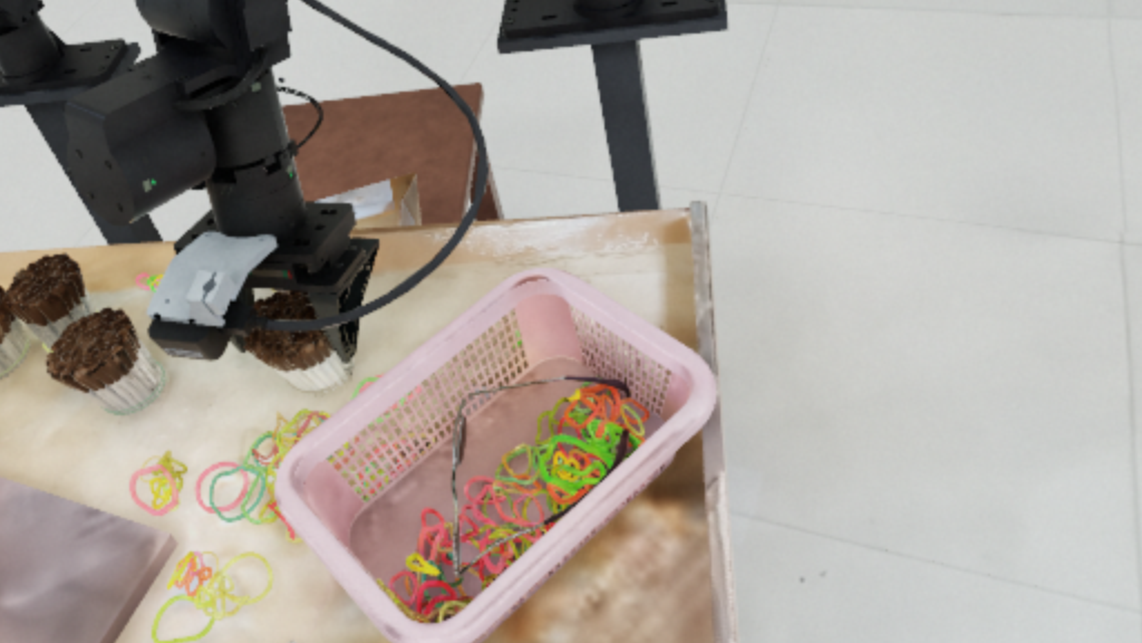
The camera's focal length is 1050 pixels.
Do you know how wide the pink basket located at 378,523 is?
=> 23.1 cm.
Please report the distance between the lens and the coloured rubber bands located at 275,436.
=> 69.5 cm.
